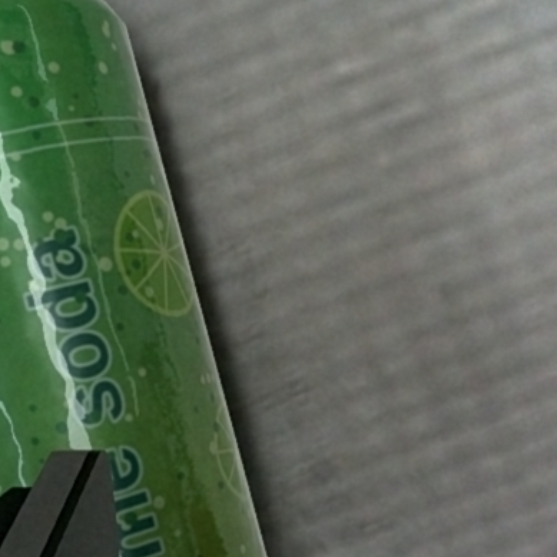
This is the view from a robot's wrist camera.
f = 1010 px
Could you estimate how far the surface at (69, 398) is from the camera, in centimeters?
19.1 cm.
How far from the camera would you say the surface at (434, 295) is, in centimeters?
24.0 cm.
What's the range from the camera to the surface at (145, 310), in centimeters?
19.9 cm.
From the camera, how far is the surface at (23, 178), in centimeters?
19.2 cm.
